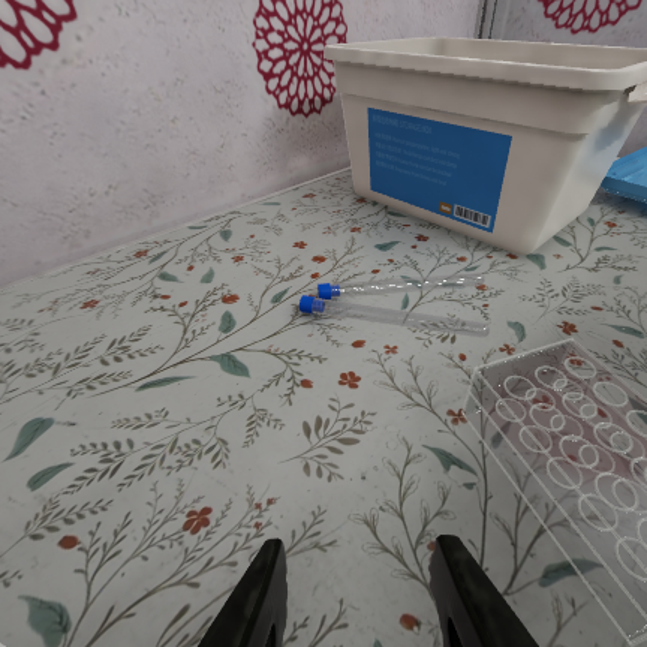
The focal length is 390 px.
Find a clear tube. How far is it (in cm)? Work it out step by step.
Position in the image: (442, 282)
Endpoints: (331, 291), (485, 279)
Apparent size = √((485 − 331)² + (291 − 279)²) = 154 px
Real size ≈ 14.6 cm
Distance = focal length × real size ÷ apparent size = 390 × 14.6 ÷ 154 = 37.0 cm
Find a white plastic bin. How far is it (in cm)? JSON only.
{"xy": [432, 153], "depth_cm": 42.5}
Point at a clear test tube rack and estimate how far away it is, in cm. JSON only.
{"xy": [634, 530], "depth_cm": 15.8}
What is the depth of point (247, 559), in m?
0.191
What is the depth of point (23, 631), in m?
0.169
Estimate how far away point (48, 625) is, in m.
0.170
